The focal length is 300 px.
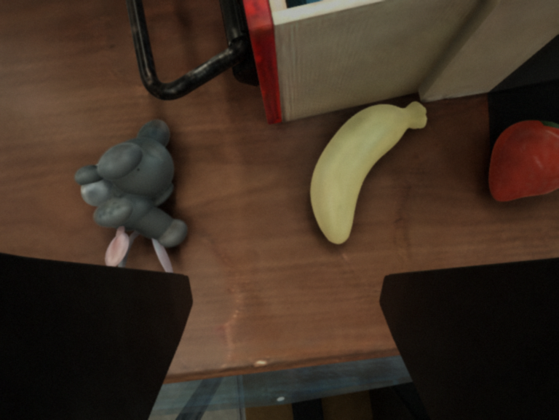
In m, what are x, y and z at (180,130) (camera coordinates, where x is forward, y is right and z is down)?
(0.198, -0.065, -0.052)

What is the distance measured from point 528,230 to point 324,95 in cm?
14.4

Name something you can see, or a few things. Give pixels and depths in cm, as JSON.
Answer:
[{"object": "red strawberry", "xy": [515, 175], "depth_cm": 16.0}, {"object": "wooden drawer", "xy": [322, 57], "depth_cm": 13.5}, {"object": "yellow banana", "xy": [329, 179], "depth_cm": 16.3}, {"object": "grey plush toy", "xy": [136, 200], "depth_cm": 16.5}]

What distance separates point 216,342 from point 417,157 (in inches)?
6.51

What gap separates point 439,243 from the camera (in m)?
0.181

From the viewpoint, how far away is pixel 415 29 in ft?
0.427

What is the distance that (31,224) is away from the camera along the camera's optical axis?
19.4 centimetres

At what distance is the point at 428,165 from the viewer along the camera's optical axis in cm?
18.8

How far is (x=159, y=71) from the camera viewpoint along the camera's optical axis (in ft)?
0.670

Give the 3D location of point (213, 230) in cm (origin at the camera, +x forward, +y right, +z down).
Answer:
(18.9, -4.1, 1.2)

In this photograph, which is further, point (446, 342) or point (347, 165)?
point (347, 165)

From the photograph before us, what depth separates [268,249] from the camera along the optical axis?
0.186 metres

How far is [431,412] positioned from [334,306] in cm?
11.2

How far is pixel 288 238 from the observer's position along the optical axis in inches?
7.32

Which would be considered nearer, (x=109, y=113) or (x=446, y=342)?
(x=446, y=342)

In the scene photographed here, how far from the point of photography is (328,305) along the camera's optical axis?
180mm

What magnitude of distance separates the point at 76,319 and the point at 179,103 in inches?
7.14

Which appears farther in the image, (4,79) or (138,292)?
(4,79)
